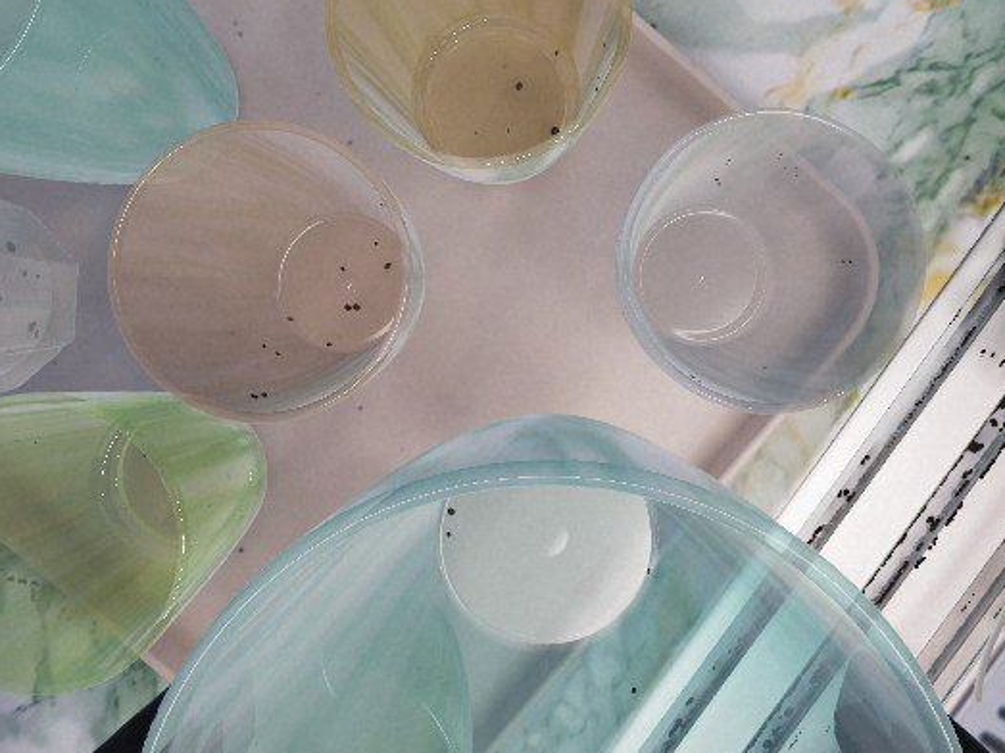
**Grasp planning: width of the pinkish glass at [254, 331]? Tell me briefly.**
7.4 cm wide.

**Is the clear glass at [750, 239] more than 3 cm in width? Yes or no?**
yes

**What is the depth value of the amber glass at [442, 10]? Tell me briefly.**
The amber glass at [442, 10] sits about 23.2 cm away.

